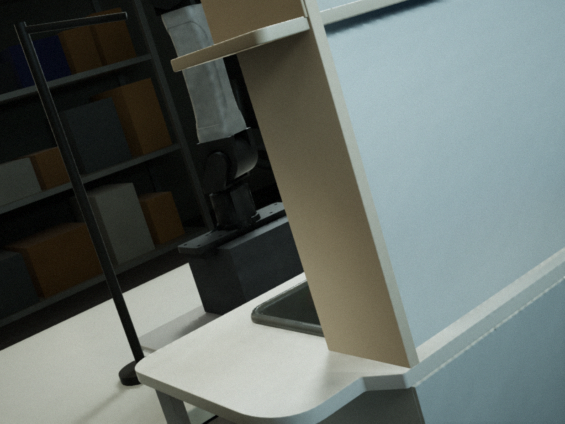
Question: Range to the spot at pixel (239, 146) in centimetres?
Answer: 113.9

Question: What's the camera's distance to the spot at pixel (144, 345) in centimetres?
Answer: 116.5

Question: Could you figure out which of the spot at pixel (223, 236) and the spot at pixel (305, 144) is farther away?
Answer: spot at pixel (223, 236)

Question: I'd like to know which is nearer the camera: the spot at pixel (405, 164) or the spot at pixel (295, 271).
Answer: spot at pixel (405, 164)

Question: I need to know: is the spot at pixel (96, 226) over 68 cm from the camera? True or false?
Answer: True.

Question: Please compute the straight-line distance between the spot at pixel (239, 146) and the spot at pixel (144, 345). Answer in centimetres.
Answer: 33.8

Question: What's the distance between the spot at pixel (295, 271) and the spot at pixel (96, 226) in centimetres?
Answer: 31.5

